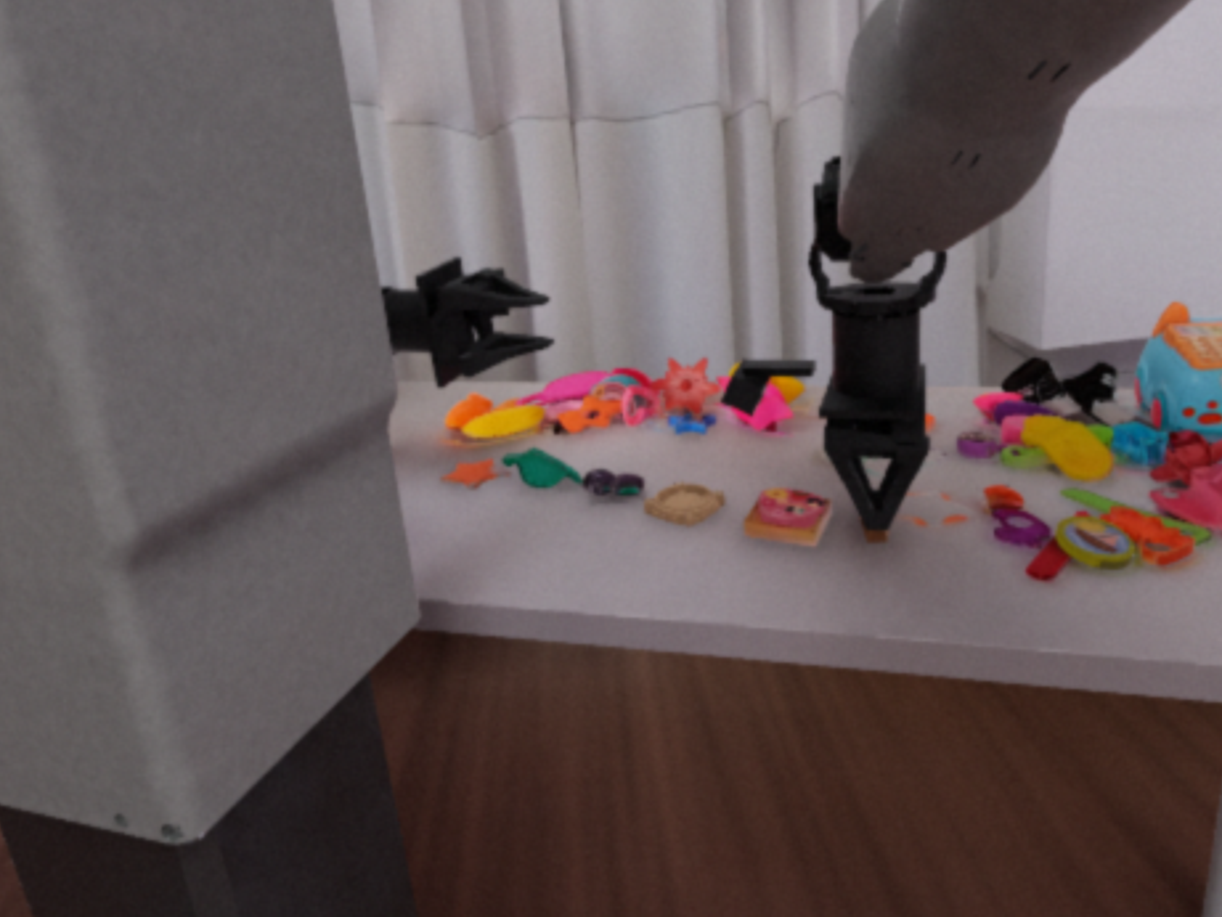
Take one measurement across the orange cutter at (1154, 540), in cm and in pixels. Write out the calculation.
True span ≈ 5.8 cm
Edge pixels: (1108, 514), (1184, 558)
Apparent span = √((1184 − 1108)² + (558 − 514)²) = 88 px
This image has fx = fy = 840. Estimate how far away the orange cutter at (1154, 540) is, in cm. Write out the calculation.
Depth = focal length × true span ÷ apparent span = 840 × 5.8 ÷ 88 = 55.4 cm
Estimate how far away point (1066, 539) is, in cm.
56.1
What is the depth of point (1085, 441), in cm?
69.1
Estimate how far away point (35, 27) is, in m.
0.236
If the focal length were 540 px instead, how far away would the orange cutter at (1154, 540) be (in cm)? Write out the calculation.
Depth = focal length × true span ÷ apparent span = 540 × 5.8 ÷ 88 = 35.6 cm
